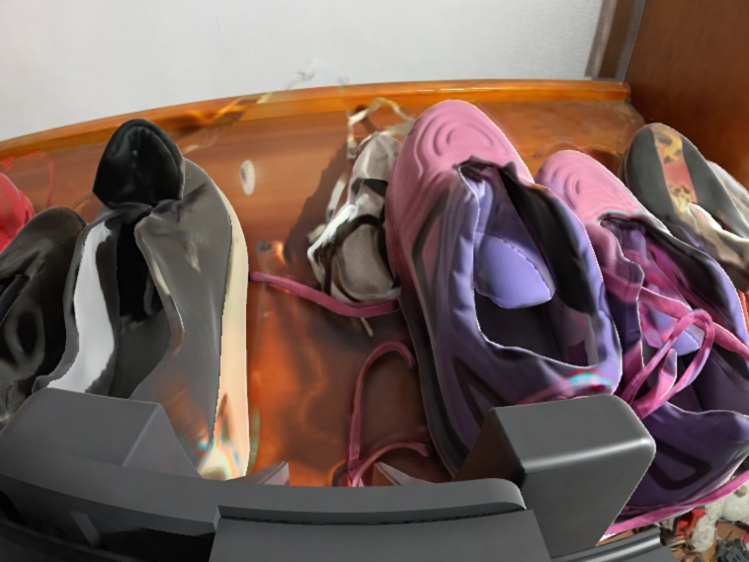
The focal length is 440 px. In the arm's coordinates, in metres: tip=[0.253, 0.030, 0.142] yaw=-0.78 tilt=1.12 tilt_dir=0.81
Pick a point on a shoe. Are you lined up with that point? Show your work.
Shoe: at (341, 265)
Going straight down, the gripper lands at: (337, 509)
Gap right in the image ≈ 0.002 m
Gap up in the image ≈ 0.169 m
Image right, in the arm's axes = (cos(yaw), sin(yaw)) = (cos(-0.78), sin(-0.78)) = (0.711, -0.703)
Image up, in the arm's axes = (-sin(yaw), cos(yaw)) = (0.703, 0.711)
Move = gap right * image right + gap up * image up = 0.002 * (0.711, -0.703) + 0.169 * (0.703, 0.711) = (0.120, 0.119) m
New position = tip + move = (0.253, 0.030) + (0.120, 0.119) = (0.373, 0.149) m
Length of the move = sqrt(0.120^2 + 0.119^2) = 0.169 m
Lined up (within 0.02 m)? 0.169 >= 0.02, so no
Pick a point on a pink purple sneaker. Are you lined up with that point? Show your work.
Pink purple sneaker: at (463, 162)
Going straight down, the gripper lands at: (337, 509)
Gap right in the image ≈ 0.085 m
Gap up in the image ≈ 0.195 m
Image right, in the arm's axes = (cos(yaw), sin(yaw)) = (cos(-0.78), sin(-0.78)) = (0.711, -0.703)
Image up, in the arm's axes = (-sin(yaw), cos(yaw)) = (0.703, 0.711)
Move = gap right * image right + gap up * image up = 0.085 * (0.711, -0.703) + 0.195 * (0.703, 0.711) = (0.198, 0.079) m
New position = tip + move = (0.253, 0.030) + (0.198, 0.079) = (0.451, 0.109) m
Length of the move = sqrt(0.198^2 + 0.079^2) = 0.213 m
Lined up (within 0.02 m)? 0.213 >= 0.02, so no
